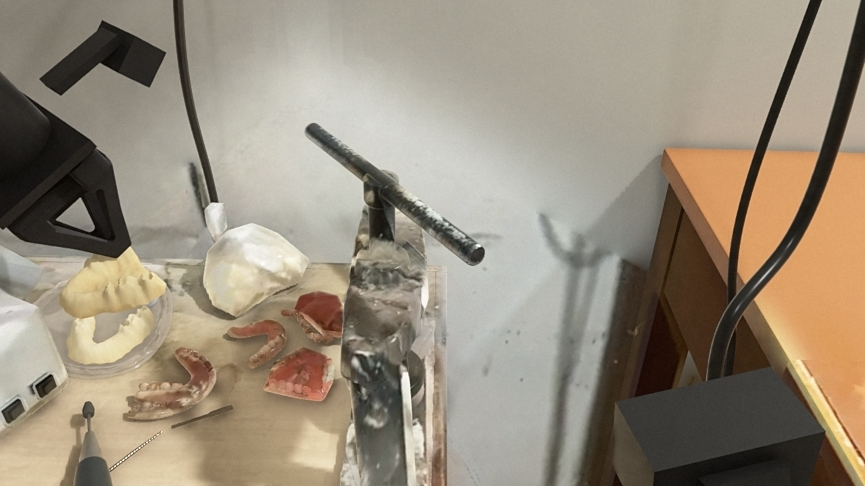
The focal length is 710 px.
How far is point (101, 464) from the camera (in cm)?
47.0
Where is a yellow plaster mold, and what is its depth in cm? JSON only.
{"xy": [104, 354], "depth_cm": 57.2}
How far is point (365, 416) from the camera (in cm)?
43.7
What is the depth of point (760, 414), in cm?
17.0
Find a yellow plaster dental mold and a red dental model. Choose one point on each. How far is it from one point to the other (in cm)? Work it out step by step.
Yellow plaster dental mold: pixel (132, 283), depth: about 45.2 cm
Red dental model: pixel (319, 302), depth: about 60.9 cm
Gap across the image: about 9.7 cm
Depth gap = 60.9 - 45.2 = 15.7 cm
Distance = sqrt(gap across the image^2 + depth gap^2) = sqrt(9.7^2 + 15.7^2) = 18.5 cm
